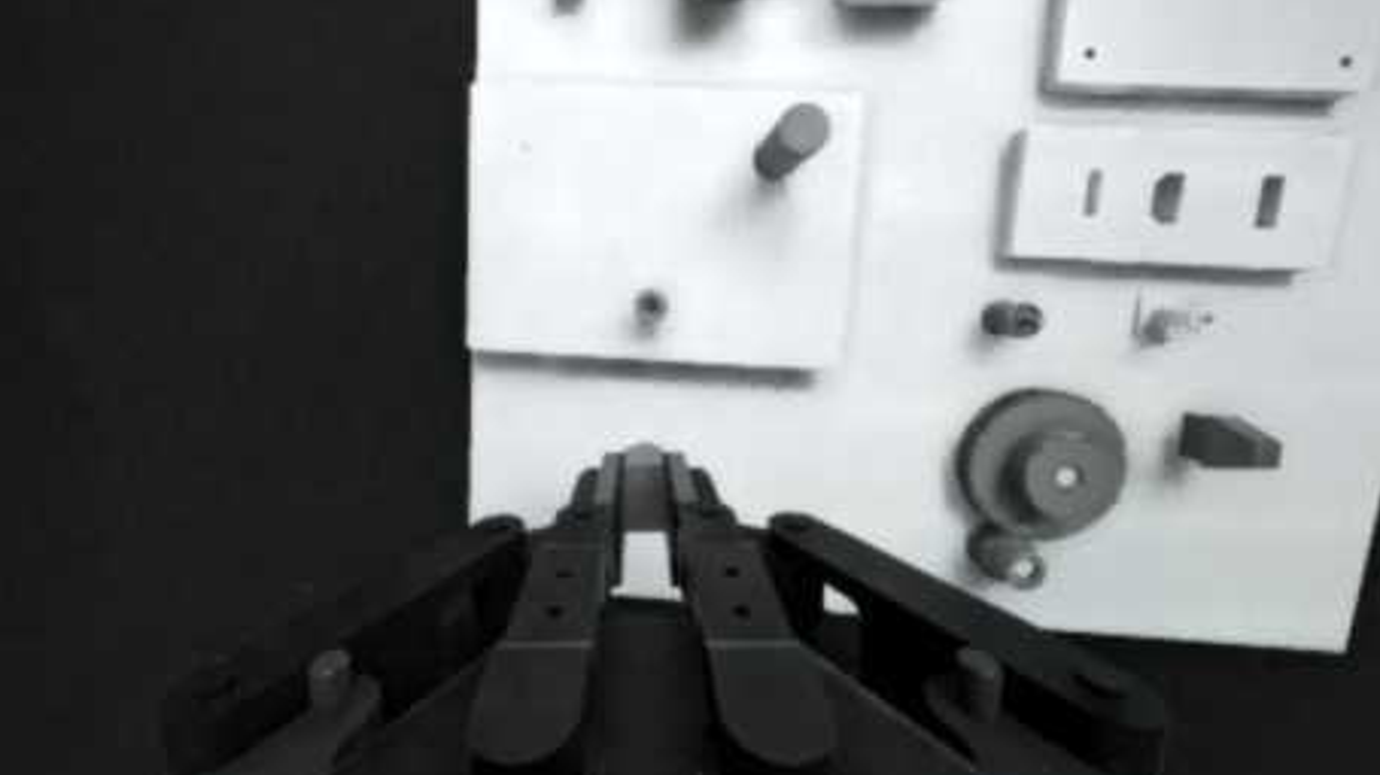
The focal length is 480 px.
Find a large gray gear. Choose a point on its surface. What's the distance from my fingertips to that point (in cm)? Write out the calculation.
Where the fingertips would meet: at (644, 495), depth ~ 14.7 cm
Large gray gear: at (1013, 475), depth ~ 19.1 cm
Ahead = object depth - fingertip depth = 19.1 - 14.7 = 4.4 cm
Right of the fingertips ~ 14.8 cm
Down from the fingertips ~ 0.8 cm
Total distance = sqrt(ahead**2 + right**2 + down**2) = sqrt(4.4**2 + 14.8**2 + 0.8**2) = 15.5 cm
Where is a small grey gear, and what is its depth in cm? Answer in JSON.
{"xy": [986, 554], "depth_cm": 19.9}
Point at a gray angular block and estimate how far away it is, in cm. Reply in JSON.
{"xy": [1226, 439], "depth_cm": 18.3}
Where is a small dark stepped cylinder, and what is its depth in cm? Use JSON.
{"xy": [1016, 326], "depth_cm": 18.6}
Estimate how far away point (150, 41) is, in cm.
21.0
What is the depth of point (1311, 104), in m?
0.185
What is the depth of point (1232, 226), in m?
0.183
